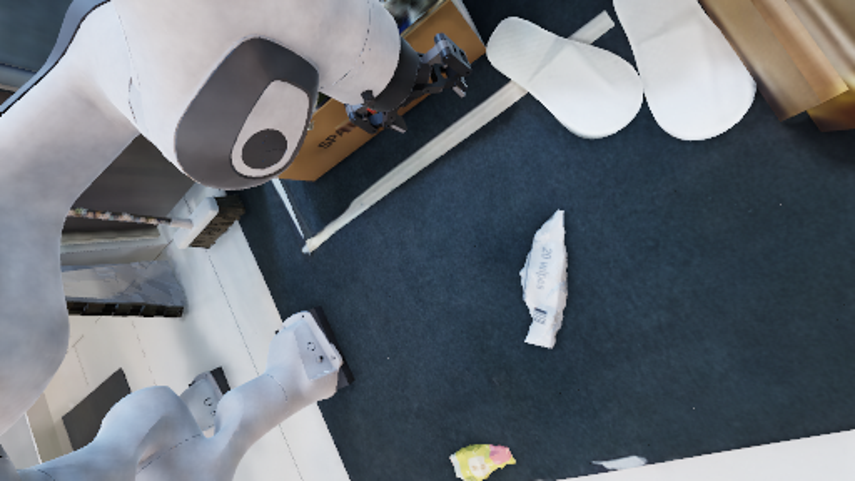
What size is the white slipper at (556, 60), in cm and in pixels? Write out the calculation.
Physical size: about 27.4 cm
Edge pixels: (507, 18), (629, 122)
Size in pixels = sqrt((629 - 507)^2 + (122 - 18)^2) = 160 px
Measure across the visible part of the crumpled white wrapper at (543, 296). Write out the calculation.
Physical size: about 21.2 cm
Edge pixels: (543, 225), (543, 345)
Size in pixels = 345 - 225 = 120 px
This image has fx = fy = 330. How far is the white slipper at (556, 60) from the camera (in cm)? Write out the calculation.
Distance = focal length * physical size / size in pixels = 330 * 27.4 / 160 = 56.5 cm
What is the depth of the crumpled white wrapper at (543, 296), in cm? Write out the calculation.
Distance = focal length * physical size / size in pixels = 330 * 21.2 / 120 = 58.3 cm
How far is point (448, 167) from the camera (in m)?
0.651
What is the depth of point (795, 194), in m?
0.439
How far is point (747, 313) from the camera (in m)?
0.472
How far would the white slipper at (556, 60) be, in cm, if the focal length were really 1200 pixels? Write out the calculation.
Distance = focal length * physical size / size in pixels = 1200 * 27.4 / 160 = 205.5 cm
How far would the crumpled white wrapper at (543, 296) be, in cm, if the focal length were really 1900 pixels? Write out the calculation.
Distance = focal length * physical size / size in pixels = 1900 * 21.2 / 120 = 335.7 cm
